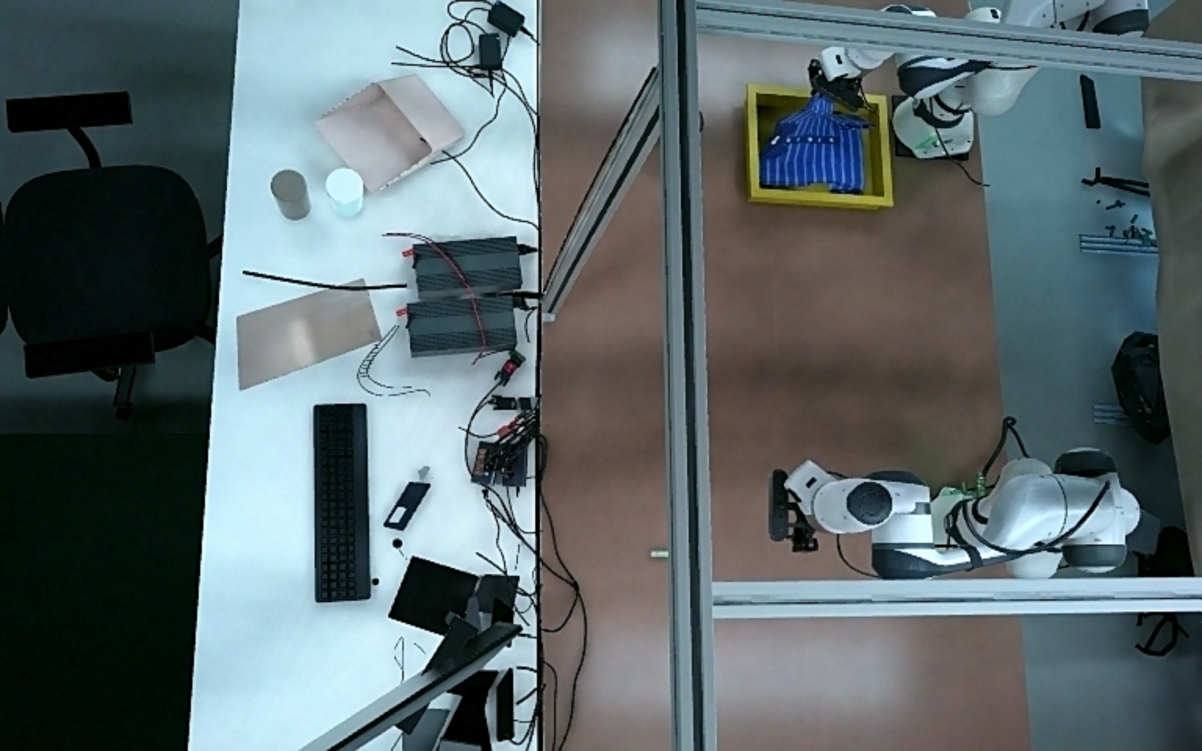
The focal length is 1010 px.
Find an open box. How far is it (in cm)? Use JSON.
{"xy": [379, 121], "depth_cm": 241.6}
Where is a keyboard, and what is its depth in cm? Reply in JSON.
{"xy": [340, 538], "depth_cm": 219.4}
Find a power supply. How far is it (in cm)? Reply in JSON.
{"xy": [449, 323], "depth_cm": 229.6}
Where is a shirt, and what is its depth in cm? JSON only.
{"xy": [789, 165], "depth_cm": 256.8}
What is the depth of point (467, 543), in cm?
226.0
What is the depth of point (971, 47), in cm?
129.7
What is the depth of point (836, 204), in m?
2.569
